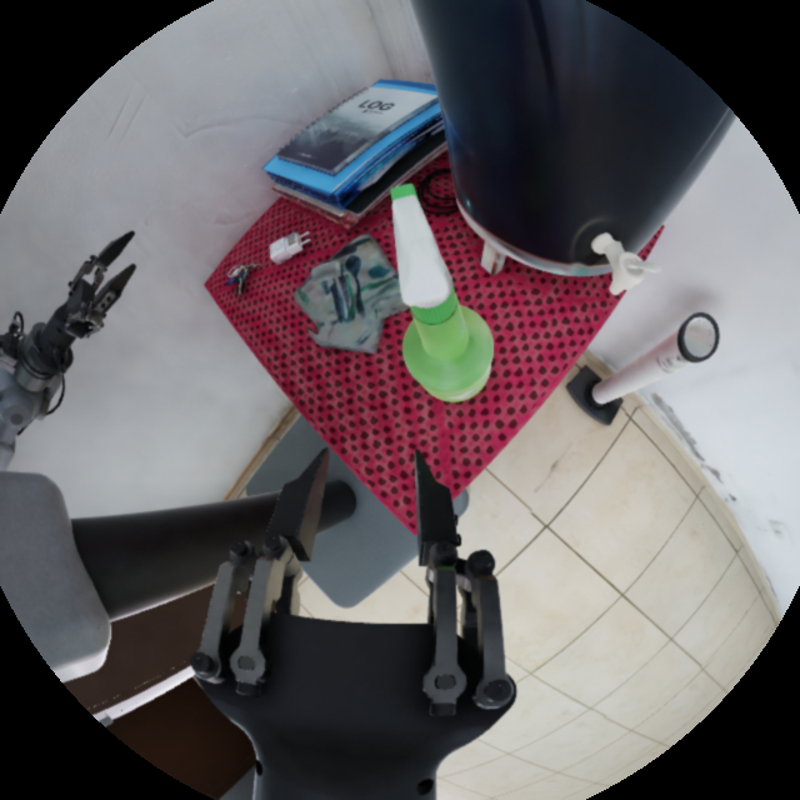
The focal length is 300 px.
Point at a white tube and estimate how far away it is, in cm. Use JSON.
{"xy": [600, 396], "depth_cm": 82.9}
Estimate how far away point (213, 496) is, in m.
1.129
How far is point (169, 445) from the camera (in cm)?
73.8
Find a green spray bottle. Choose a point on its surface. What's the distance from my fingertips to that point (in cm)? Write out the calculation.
Where the fingertips would meet: at (371, 452), depth ~ 15.5 cm
Green spray bottle: at (450, 373), depth ~ 25.0 cm
Ahead = object depth - fingertip depth = 25.0 - 15.5 = 9.5 cm
Right of the fingertips ~ 5.7 cm
Down from the fingertips ~ -4.9 cm
Total distance = sqrt(ahead**2 + right**2 + down**2) = sqrt(9.5**2 + 5.7**2 + (-4.9)**2) = 12.1 cm
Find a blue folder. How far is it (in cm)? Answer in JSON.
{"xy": [331, 186], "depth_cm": 33.2}
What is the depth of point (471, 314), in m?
0.254
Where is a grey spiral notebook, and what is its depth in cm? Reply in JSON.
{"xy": [348, 125], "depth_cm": 33.7}
